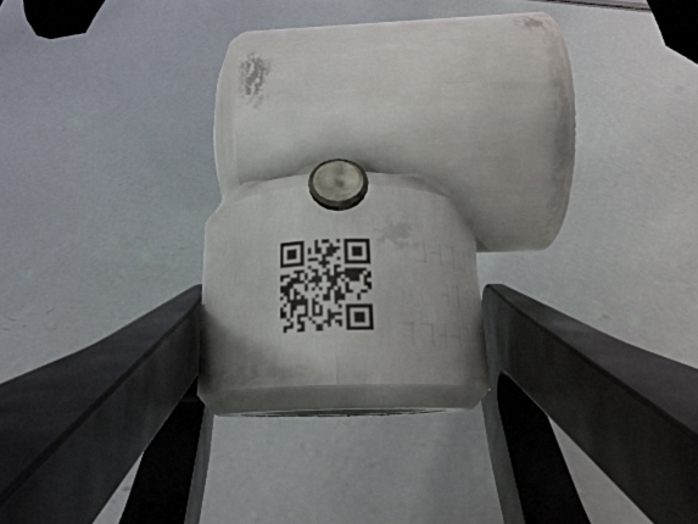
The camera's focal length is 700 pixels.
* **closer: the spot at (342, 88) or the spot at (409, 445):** The spot at (342, 88)
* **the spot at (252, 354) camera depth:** 8.1 centimeters
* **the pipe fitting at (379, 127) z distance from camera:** 8.8 centimeters
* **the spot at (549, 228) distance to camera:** 9.5 centimeters
